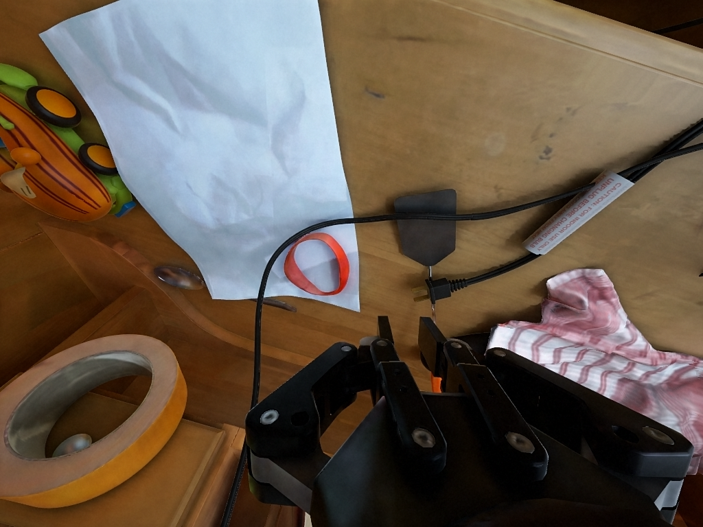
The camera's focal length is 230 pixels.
In the wrist view, the vertical jog that puts the tool tip in line with the spot at pixel (301,142) is 5.4 inches up.
In the wrist view, the vertical jog that puts the tool tip in line with the black power cord seen at (608,184) is 4.0 inches up.
In the wrist view, the vertical jog that puts the tool tip in line with the spot at pixel (325,162) is 4.8 inches up.
In the wrist view, the vertical jog that puts the tool tip in line with the spot at pixel (163,183) is 4.4 inches up.
Along where the gripper points, the separation between its tips and the black power cord seen at (608,184) is 0.6 inches.
To grasp the black power cord seen at (608,184), the jaws have to slide right.
The approach depth from the fingertips to the spot at pixel (163,183) is about 2.9 inches.
Along the tool axis, the spot at pixel (325,162) sits beyond the tool tip by 1.6 inches.
